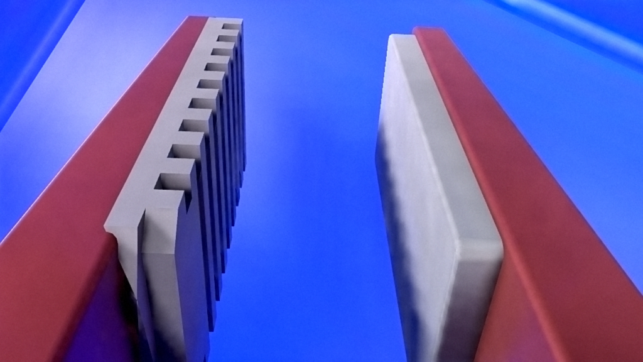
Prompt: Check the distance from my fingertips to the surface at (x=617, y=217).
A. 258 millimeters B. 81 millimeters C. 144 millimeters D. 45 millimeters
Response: B

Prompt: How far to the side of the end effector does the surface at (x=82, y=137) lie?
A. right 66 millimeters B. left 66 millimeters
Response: B

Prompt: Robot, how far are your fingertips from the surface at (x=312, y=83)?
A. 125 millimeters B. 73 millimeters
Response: B

